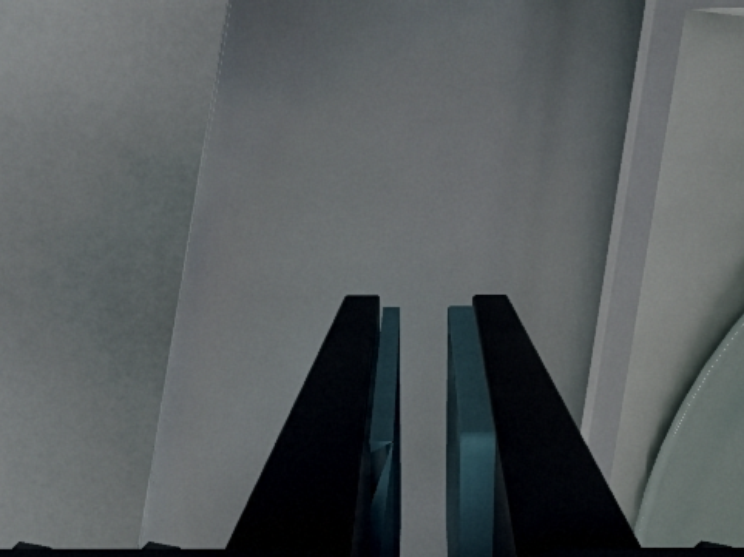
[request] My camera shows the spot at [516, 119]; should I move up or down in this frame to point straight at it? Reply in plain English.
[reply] Seen from the hand camera, aiming at the spot at [516, 119] calls for a shift up.
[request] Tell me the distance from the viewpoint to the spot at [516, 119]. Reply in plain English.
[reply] Looking through the camera, the spot at [516, 119] is about 317 mm away.
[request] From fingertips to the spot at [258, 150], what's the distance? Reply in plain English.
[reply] Straight-line range from the fingertips to the spot at [258, 150]: 190 mm.
